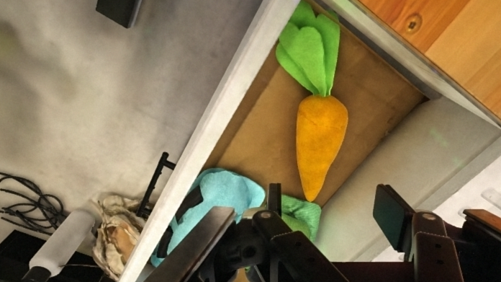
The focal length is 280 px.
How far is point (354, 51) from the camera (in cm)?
21.4
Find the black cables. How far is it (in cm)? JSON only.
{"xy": [20, 216], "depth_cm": 89.7}
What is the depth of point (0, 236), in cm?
96.4
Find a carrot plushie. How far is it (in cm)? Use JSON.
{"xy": [301, 41], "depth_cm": 19.6}
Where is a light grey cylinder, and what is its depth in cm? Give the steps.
Pixel: (63, 241)
Edge pixels: (46, 241), (68, 260)
Size in pixels = √((68 − 46)² + (260 − 241)²) = 29 px
True size ≈ 7.7 cm
Distance = focal length × true size / size in pixels = 280 × 7.7 / 29 = 74.3 cm
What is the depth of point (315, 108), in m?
0.206
